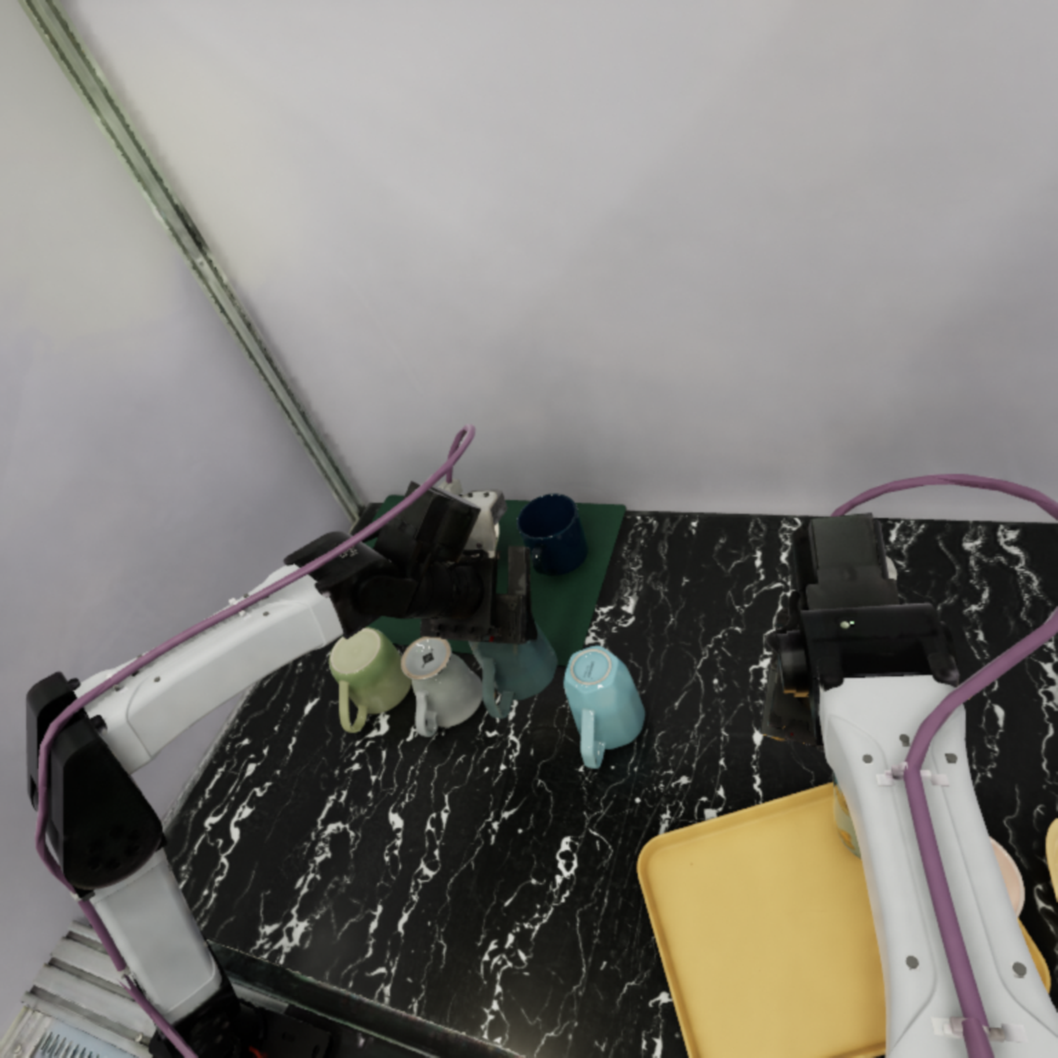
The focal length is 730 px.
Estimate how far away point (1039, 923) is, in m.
0.638
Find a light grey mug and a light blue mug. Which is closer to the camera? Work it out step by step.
Light grey mug: pixel (451, 706), depth ~ 92.7 cm
Light blue mug: pixel (616, 706), depth ~ 81.1 cm
Depths: 81.1 < 92.7
Closer to the camera: light blue mug
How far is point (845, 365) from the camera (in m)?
0.882
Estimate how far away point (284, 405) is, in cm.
118.0
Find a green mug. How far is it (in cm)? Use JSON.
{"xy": [357, 657], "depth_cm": 95.6}
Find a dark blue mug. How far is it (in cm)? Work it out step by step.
Pixel: (561, 525)
Endpoints: (540, 496), (566, 574)
Span in the image = sqrt((566 - 540)**2 + (574 - 496)**2) = 82 px
True span ~ 12.1 cm
Distance = focal length * true span / span in the image = 730 * 12.1 / 82 = 107.7 cm
